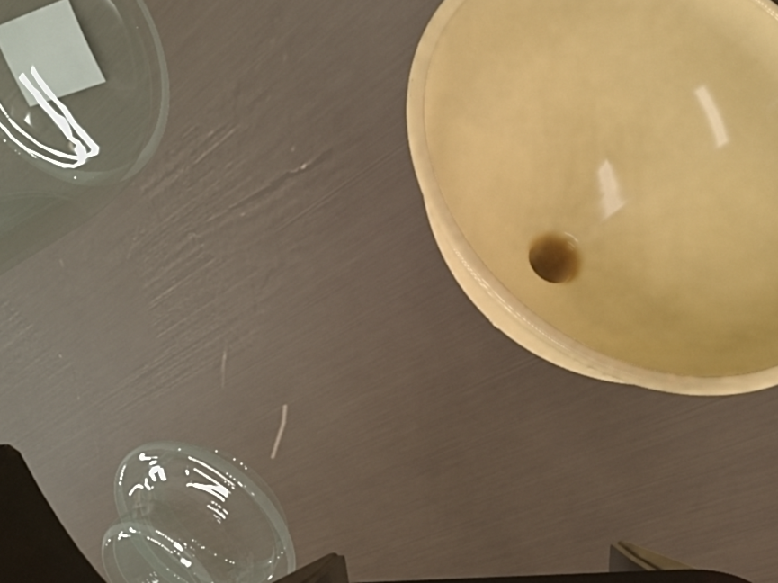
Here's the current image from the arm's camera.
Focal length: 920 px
Which of the two, the spot at pixel [183, 204] or the spot at pixel [709, 255], is closer to the fingers of the gripper? Answer in a sentence.
The spot at pixel [709, 255] is closer.
The funnel at pixel [603, 166] is the target. How far do I shift sideways and vertically to align? Reply in plain English.
4.4 centimeters right and 0.8 centimeters up to line up with the funnel at pixel [603, 166].
Determine the left-right offset of the spot at pixel [377, 356] from the fingertips. Tell me briefly.
2.6 centimeters left, approximately.
Along the tool's pointing axis, how far past the tip is the funnel at pixel [603, 166]? Tell me briefly.
The funnel at pixel [603, 166]: 13.9 centimeters.
Robot self-check: advance 40 centimeters in gripper direction; still short of the spot at pixel [377, 356]? (yes/no)
no
